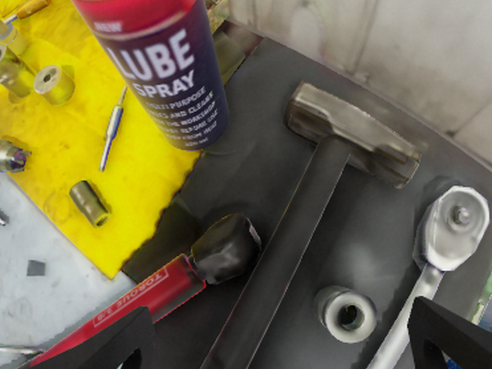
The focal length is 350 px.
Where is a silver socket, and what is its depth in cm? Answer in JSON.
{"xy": [360, 312], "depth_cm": 20.2}
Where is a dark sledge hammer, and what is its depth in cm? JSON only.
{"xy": [349, 126], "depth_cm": 22.8}
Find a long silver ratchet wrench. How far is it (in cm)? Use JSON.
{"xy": [458, 214], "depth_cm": 22.2}
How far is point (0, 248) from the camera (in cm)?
25.0
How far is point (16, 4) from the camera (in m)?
0.320
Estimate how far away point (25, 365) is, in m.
0.204
